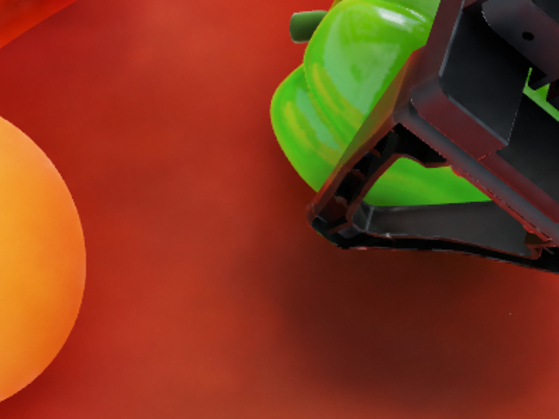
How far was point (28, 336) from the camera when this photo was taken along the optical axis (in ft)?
1.514

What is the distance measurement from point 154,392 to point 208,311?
0.026 meters

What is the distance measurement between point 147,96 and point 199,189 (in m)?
0.031

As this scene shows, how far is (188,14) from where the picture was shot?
55.2 cm

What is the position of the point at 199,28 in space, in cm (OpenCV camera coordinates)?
(-2.2, -5.0, 55.1)

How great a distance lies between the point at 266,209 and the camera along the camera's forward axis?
0.532 meters

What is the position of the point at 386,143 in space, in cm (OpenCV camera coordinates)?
(2.3, -1.4, 43.4)

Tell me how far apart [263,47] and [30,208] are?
113 millimetres

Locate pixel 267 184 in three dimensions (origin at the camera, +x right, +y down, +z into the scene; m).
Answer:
(-0.003, -0.007, 0.534)

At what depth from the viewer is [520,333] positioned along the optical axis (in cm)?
52.3

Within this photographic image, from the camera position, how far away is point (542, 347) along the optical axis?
522 millimetres

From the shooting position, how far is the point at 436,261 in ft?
1.736

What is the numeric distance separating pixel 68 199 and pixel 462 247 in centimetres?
9.6

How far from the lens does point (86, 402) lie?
0.512 meters

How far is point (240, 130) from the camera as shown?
1.771 feet

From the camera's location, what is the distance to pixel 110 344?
518 mm
